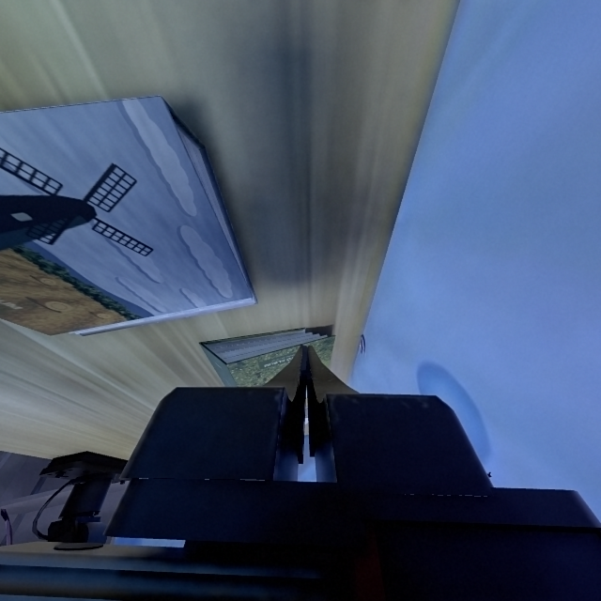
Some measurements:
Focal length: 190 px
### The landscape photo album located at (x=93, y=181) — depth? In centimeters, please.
8

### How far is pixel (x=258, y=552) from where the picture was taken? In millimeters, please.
28

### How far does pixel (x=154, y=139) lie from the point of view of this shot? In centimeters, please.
8

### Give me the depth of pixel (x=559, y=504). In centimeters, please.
2

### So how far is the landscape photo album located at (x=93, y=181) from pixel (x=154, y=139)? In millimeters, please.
36

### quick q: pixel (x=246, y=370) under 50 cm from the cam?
Yep.

